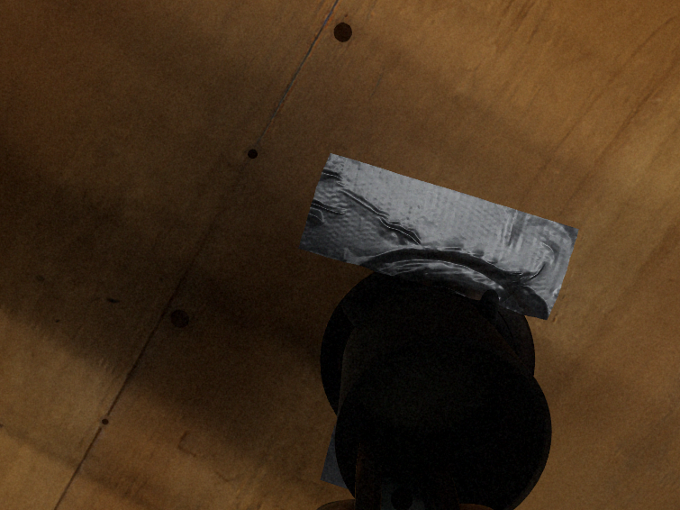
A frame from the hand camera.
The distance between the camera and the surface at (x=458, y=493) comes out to 206 millimetres.
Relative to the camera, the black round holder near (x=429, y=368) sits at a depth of 244 millimetres.
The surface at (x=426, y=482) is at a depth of 158 millimetres.
